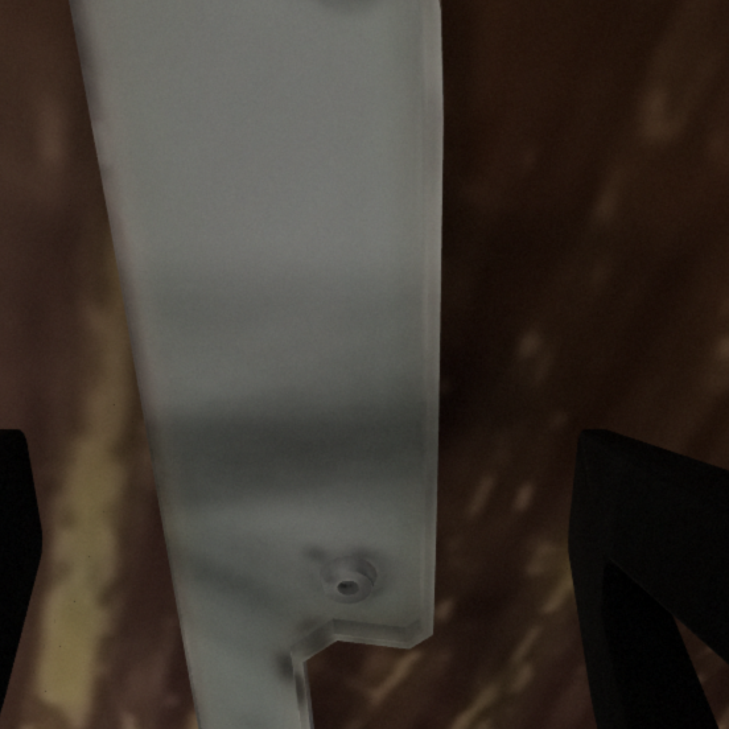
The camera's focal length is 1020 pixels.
- far object the spot at pixel (x=336, y=177) vs the spot at pixel (x=499, y=192): spot at pixel (x=499, y=192)
- farther item, the spot at pixel (x=53, y=248) vs the spot at pixel (x=246, y=288): spot at pixel (x=53, y=248)
- distance from the spot at pixel (x=336, y=177) to the spot at pixel (x=481, y=625) (metres): 0.11
- depth to the spot at pixel (x=601, y=532) (metres): 0.09
- the spot at pixel (x=481, y=625) distance to camera (metres): 0.17
- the spot at pixel (x=210, y=161) distance to camera (metres): 0.08
- real distance the spot at pixel (x=246, y=288) to the spot at pixel (x=499, y=192) (metres): 0.04
